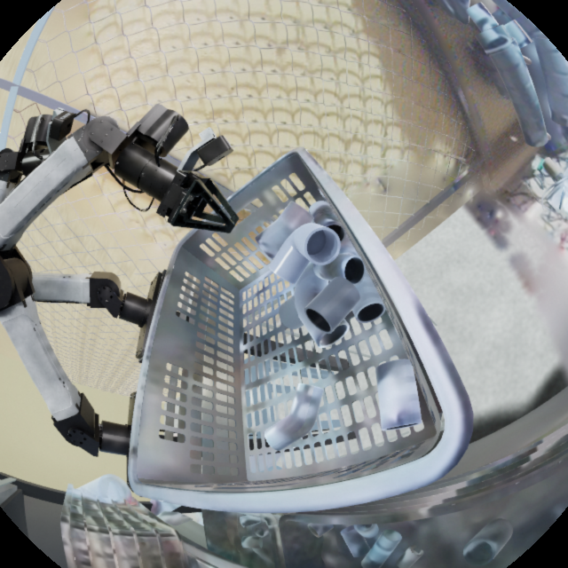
Query: Measure how far the surface at <206, 398> and the grey plastic elbow at <286, 267> are from each other.
Result: 22.0 centimeters
Query: Estimate the depth separation of the grey plastic elbow at <286, 267> relative to the fitting at <401, 375>.
Result: 12.5 centimeters
Query: Pick the farther one: the surface at <295, 415> or the surface at <206, 398>.
Result: the surface at <206, 398>
Query: i need the depth for the grey plastic basket at <226, 463>
Result: 27.3 centimeters
Query: Where along the depth axis is the surface at <345, 550>, counting from the camera?
Result: 26.6 centimeters
Query: In terms of distance from the camera, does the surface at <165, 496> exceed the surface at <365, 551>?
Result: no
Query: How far away does the surface at <327, 237> sit from the point where this was shot?
Result: 32.8 centimeters
Query: Are the camera and the surface at <371, 316> separated by more than 50 centimeters?
Result: no
